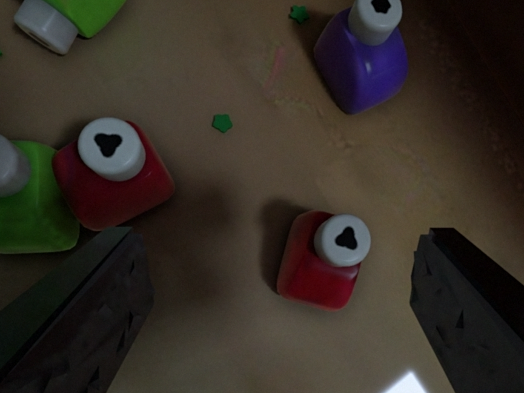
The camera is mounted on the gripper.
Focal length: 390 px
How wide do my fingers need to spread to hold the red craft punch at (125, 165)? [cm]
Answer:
Just about 3.0 cm.
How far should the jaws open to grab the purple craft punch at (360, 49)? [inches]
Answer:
Best guess: 1.2 in.
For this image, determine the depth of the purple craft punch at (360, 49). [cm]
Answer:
Looks like 12.8 cm.
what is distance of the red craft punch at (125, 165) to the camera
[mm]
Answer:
Looks like 102 mm.
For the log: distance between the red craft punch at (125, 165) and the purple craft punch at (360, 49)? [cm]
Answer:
Estimated: 8.4 cm.
